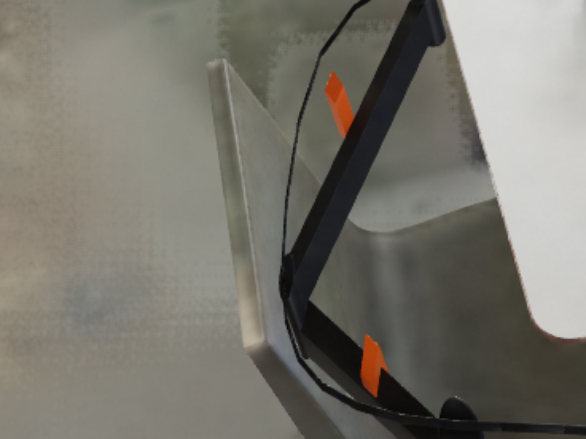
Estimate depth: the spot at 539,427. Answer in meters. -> 1.56 metres.
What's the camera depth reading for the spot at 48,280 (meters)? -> 3.21 metres.
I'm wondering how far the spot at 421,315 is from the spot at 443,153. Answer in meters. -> 0.74 metres.
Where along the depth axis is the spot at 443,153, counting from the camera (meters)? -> 3.24 metres.
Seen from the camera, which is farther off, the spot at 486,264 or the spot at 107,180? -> The spot at 107,180.
